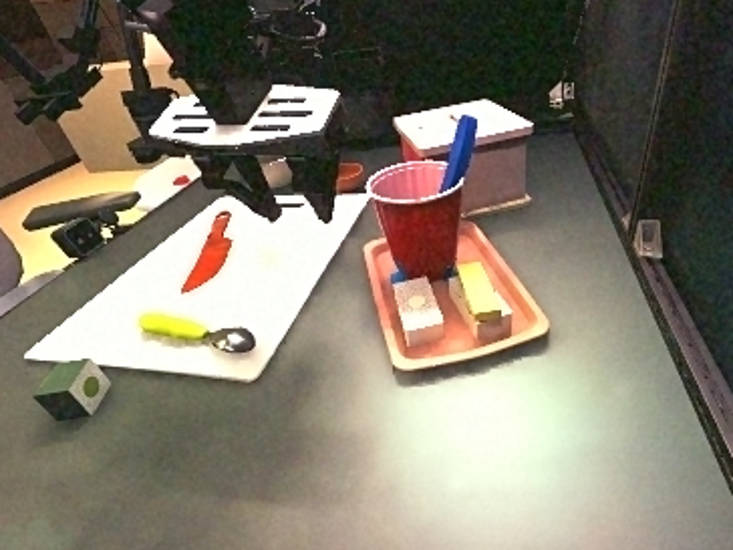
> Is the light gray block at (480, 327) more distant from the camera than 0.8 m?
nope
> How far is the white cutting board at (103, 333) from me, looking through this camera? A rough figure will do. Use a full sentence.
The range from the camera to the white cutting board at (103, 333) is 0.48 m.
> Find the distance between the small crackle-patterned block at (415, 295) and the light gray block at (480, 327). A rough figure will do. Use a full sentence.
The small crackle-patterned block at (415, 295) and the light gray block at (480, 327) sit about 0.07 m from each other.
> Find the distance between the small crackle-patterned block at (415, 295) and the camera. A rough figure will do. Use a full sentence.
The small crackle-patterned block at (415, 295) has a depth from the camera of 0.40 m.
> Please report the distance between the lens and the spot at (29, 494). A rough figure will do. Tell me briefly.
The depth of the spot at (29, 494) is 0.34 m.
> The spot at (411, 174) vs the red party cup at (419, 230), which is nearer the lens? Use a full sentence.
The spot at (411, 174) and the red party cup at (419, 230) differ in depth, and the closer of them is the red party cup at (419, 230).
